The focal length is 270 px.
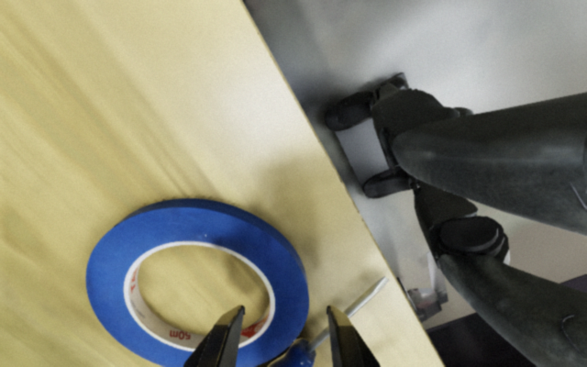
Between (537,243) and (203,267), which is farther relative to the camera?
(537,243)

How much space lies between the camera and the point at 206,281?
159mm

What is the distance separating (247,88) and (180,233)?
76 millimetres

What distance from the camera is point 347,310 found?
6.22 inches

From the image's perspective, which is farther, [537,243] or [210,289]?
[537,243]

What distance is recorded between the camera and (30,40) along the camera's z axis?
109 mm

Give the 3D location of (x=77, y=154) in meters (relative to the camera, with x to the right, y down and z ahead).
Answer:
(-0.102, -0.014, 0.128)

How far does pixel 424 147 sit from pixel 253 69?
22.5 cm

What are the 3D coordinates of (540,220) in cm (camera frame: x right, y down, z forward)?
(17.8, 2.7, 19.6)

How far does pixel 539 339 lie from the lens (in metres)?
0.275

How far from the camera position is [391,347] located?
0.182m

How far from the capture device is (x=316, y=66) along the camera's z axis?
66.3 centimetres

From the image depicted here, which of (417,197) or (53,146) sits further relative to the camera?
(417,197)

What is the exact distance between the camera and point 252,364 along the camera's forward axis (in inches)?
6.71

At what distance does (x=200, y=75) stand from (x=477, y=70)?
777 mm

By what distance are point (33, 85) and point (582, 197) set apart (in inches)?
11.45

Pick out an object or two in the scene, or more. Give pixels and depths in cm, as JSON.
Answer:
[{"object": "blue tape roll", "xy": [272, 338], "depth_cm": 16.2}]

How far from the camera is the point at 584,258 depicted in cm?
89.9
